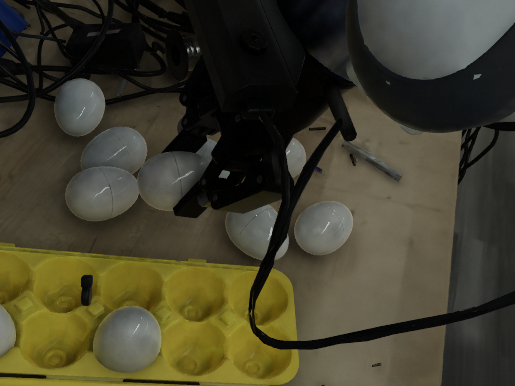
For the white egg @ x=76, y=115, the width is 0.045 meters.
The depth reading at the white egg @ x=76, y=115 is 0.644 meters.
